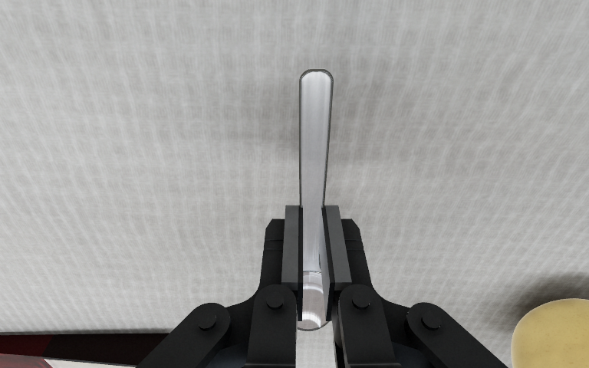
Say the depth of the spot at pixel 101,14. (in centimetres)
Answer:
~13.1 cm
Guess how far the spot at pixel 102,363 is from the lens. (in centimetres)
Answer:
~26.0 cm
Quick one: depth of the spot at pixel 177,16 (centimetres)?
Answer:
~13.1 cm
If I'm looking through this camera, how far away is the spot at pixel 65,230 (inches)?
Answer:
~8.1 in
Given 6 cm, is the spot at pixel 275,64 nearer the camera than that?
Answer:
No
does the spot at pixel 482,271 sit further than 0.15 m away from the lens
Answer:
Yes
